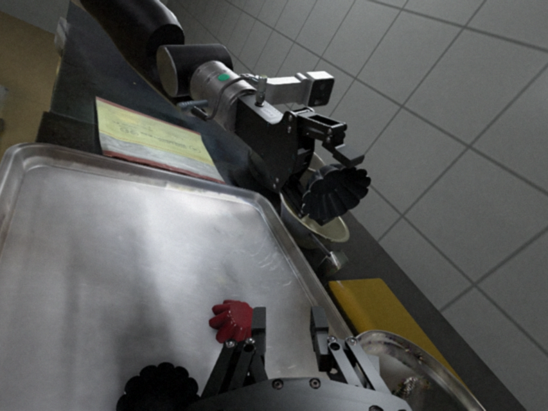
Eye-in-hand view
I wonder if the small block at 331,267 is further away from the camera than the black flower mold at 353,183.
Yes
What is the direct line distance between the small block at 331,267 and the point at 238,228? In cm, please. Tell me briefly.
approx 18.4 cm
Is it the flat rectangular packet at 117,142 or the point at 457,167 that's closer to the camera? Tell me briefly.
It looks like the flat rectangular packet at 117,142 is nearer.
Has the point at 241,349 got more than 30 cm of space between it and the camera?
No
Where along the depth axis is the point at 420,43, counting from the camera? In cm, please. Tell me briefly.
I'd estimate 82.3 cm.
